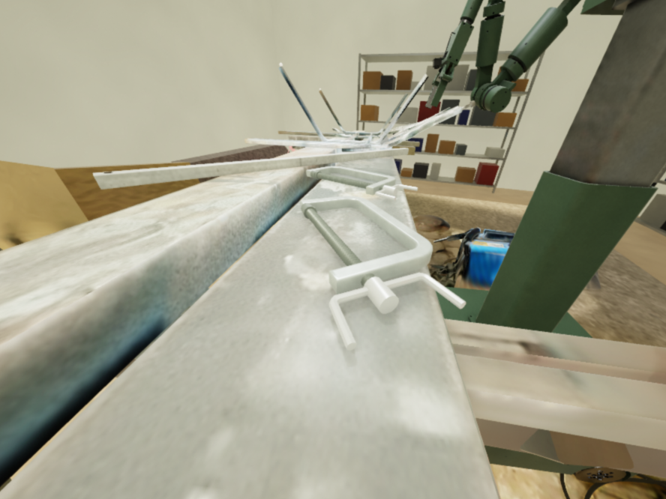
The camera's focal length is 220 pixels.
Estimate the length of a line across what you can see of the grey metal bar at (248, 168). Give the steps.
True size ≈ 40.9 cm
Edge pixels: (96, 181), (386, 157)
Size in the image = sqrt((386 - 96)^2 + (181 - 157)^2) = 291 px
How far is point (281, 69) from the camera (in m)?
0.51
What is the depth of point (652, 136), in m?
0.40
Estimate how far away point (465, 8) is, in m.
0.67
